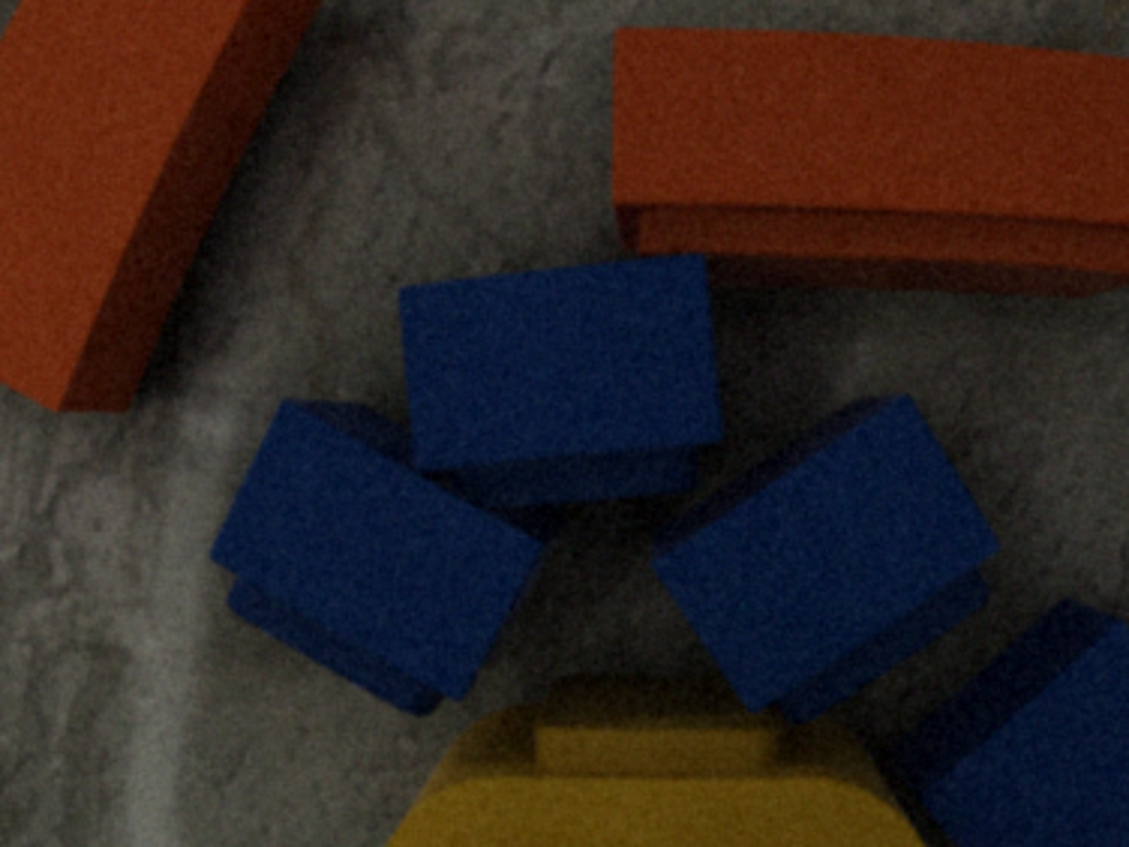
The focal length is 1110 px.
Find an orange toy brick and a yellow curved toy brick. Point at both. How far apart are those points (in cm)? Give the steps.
Orange toy brick: at (139, 52), depth ~ 11.5 cm
Yellow curved toy brick: at (662, 791), depth ~ 11.4 cm
Difference in the image plane ~ 10.5 cm
Depth difference = 11.5 - 11.4 = 0.1 cm
Straight-line distance = sqrt(difference in the image plane**2 + depth difference**2) = sqrt(10.5**2 + 0.1**2) = 10.5 cm
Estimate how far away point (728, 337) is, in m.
0.142
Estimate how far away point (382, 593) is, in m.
0.112
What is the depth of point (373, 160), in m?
0.140
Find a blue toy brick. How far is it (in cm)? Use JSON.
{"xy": [1043, 788], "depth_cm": 12.2}
